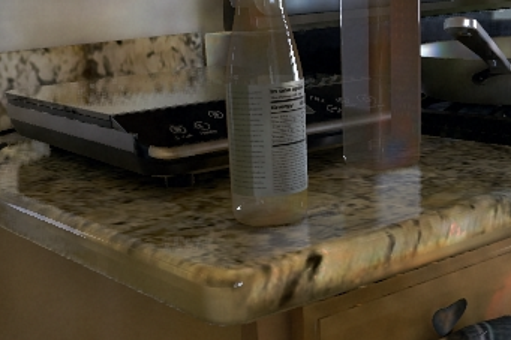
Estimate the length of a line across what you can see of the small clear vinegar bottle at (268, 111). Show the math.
Actual size: about 5.4 cm
Edge pixels: (226, 114), (305, 110)
Apparent size = sqrt((305 - 226)^2 + (114 - 110)^2) = 79 px
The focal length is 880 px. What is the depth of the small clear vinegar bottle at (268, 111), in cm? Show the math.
Distance from the camera = focal length * actual size / apparent size = 880 * 5.4 / 79 = 60.2 cm
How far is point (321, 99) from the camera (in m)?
0.830
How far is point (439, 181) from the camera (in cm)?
71.7
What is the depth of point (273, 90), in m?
0.588
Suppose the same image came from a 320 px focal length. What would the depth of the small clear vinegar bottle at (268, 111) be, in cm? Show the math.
Distance from the camera = focal length * actual size / apparent size = 320 * 5.4 / 79 = 21.9 cm
